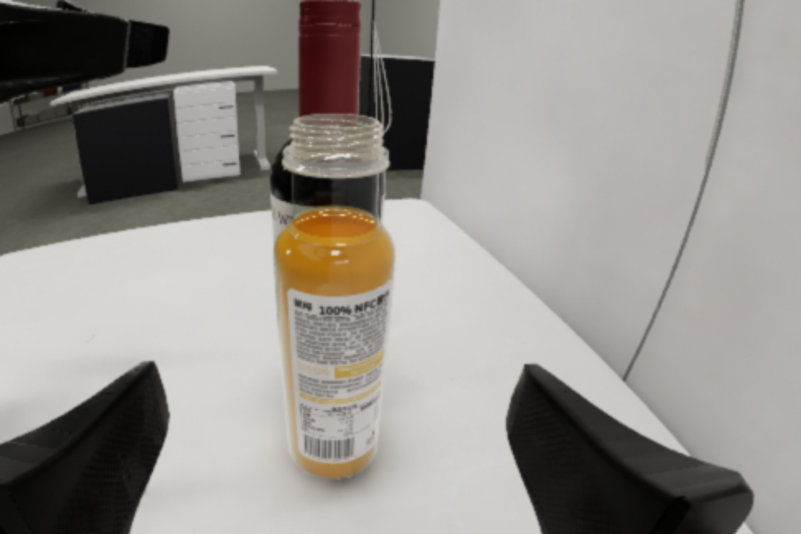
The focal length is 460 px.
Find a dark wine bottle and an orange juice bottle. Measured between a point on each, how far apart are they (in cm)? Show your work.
Dark wine bottle: at (317, 53), depth: about 18.3 cm
Orange juice bottle: at (335, 231), depth: about 16.9 cm
Gap in the image plane: about 8.9 cm
Depth gap = 18.3 - 16.9 = 1.4 cm
Distance = sqrt(gap in the image plane^2 + depth gap^2) = sqrt(8.9^2 + 1.4^2) = 9.0 cm
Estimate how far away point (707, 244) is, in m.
0.229
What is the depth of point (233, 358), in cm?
33.2
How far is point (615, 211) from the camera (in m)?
0.302
